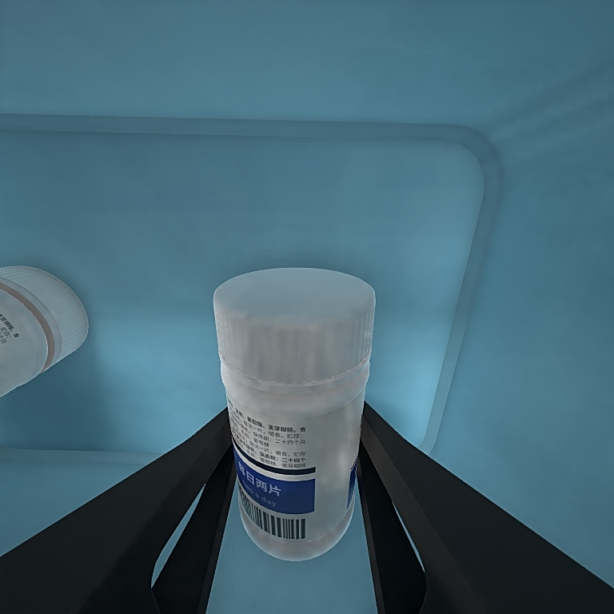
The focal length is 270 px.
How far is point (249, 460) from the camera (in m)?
0.07
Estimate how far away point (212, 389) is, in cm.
13.5
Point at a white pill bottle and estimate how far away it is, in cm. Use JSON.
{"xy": [300, 470], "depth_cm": 7.1}
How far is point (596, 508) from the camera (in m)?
0.07
